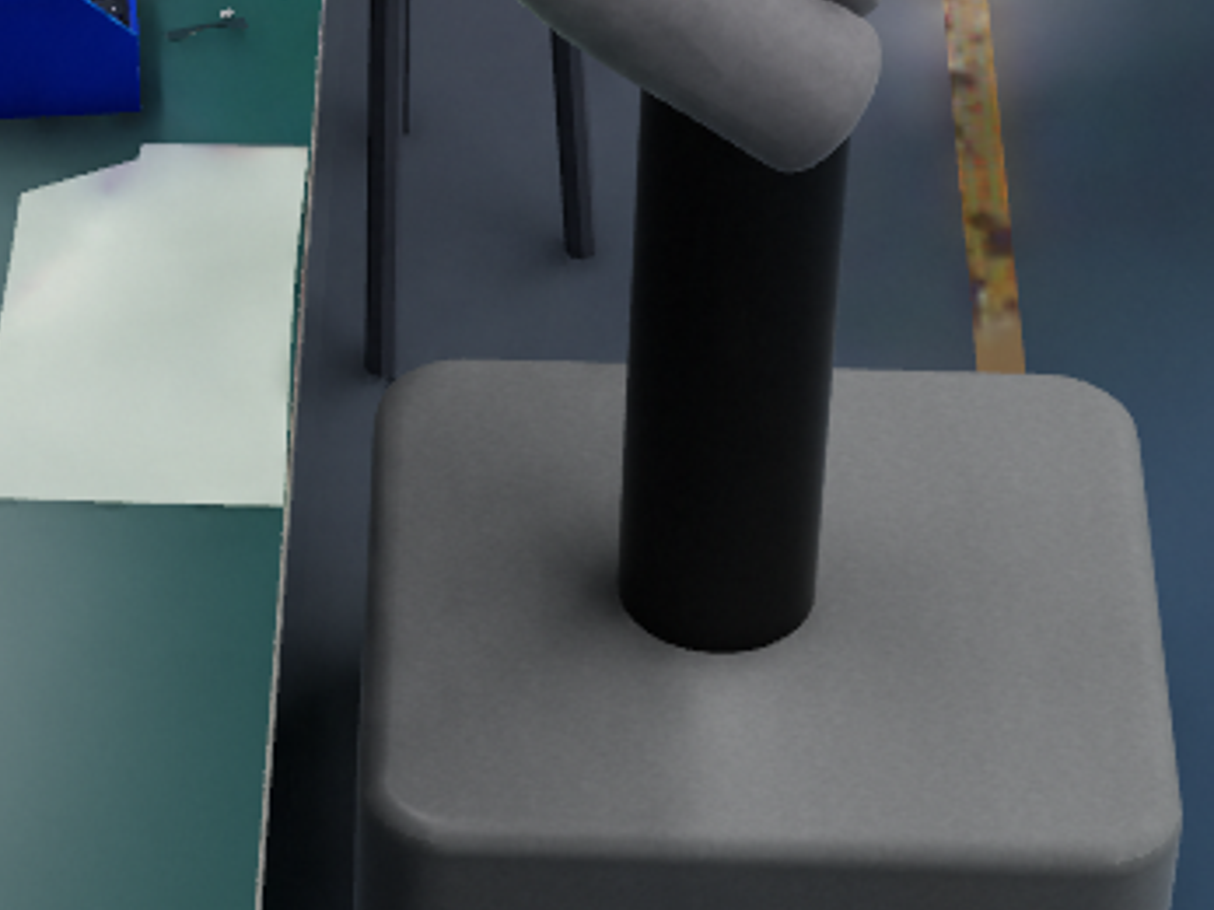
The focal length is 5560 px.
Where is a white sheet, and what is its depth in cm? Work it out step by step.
Position in the image: (145, 337)
Endpoints: (0, 312), (290, 332)
Apparent size = sqrt((290 - 0)^2 + (332 - 312)^2) = 291 px
Real size ≈ 15.6 cm
Distance from the camera = focal length * real size / apparent size = 5560 * 15.6 / 291 = 298.1 cm
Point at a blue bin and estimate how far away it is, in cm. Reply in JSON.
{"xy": [5, 29], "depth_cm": 307.6}
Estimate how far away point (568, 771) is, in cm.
351.6
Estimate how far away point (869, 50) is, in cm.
278.5
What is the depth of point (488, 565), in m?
3.668
